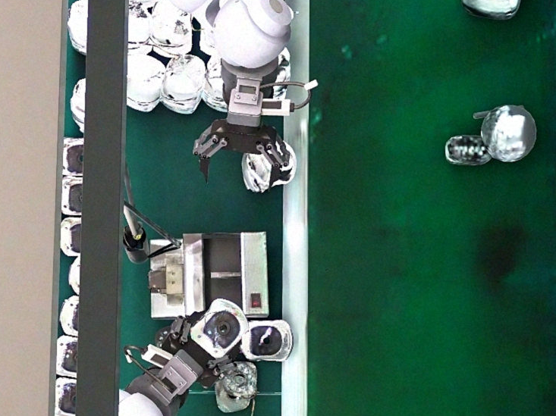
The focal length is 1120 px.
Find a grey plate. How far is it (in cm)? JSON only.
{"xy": [221, 403], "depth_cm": 185.5}
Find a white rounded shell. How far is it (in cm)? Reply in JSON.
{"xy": [191, 69], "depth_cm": 183.3}
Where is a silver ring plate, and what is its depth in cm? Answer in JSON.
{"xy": [227, 385], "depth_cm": 185.4}
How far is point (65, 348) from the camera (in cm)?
188.8
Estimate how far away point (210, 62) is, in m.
1.84
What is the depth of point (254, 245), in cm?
174.5
